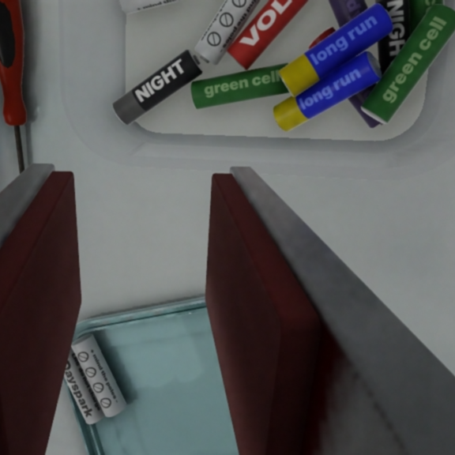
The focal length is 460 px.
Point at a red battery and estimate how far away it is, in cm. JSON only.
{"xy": [276, 20], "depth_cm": 21.4}
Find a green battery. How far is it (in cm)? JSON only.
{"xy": [414, 47], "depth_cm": 19.1}
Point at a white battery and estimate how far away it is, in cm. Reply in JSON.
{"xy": [107, 389], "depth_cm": 27.3}
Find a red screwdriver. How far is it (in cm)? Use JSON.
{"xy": [9, 13], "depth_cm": 24.5}
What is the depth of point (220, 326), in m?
0.064
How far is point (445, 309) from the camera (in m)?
0.233
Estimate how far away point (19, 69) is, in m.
0.256
